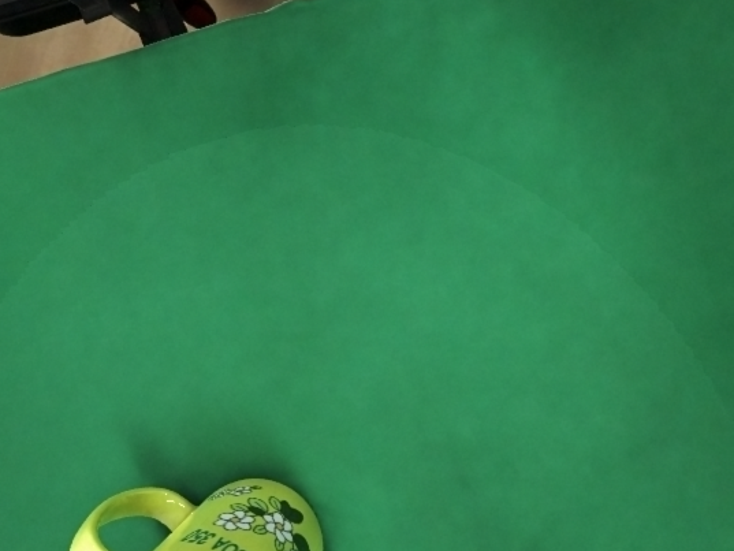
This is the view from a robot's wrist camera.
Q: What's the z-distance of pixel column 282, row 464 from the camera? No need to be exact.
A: I'd say 0.37 meters.
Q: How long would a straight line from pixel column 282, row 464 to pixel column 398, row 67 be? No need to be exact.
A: It comes to 0.26 meters.
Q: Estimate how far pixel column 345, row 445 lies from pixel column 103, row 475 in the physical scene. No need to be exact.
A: It's about 0.15 meters.
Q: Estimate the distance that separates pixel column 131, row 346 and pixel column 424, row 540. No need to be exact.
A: Approximately 0.22 meters.
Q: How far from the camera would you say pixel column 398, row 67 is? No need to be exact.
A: It's 0.34 meters away.
